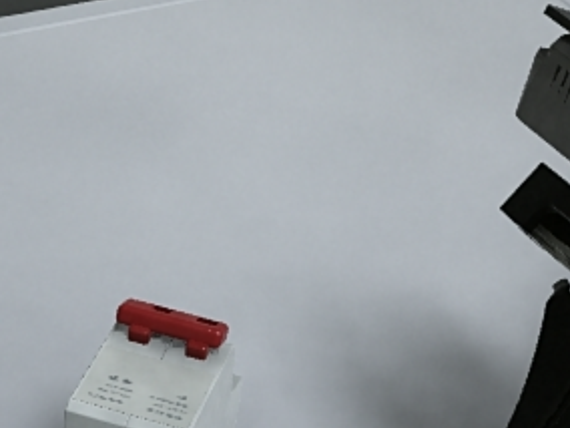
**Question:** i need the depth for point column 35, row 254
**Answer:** 576 millimetres

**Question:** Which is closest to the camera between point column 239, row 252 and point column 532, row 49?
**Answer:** point column 239, row 252

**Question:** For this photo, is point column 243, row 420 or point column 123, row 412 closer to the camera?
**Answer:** point column 123, row 412

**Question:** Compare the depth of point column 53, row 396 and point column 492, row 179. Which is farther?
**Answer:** point column 492, row 179

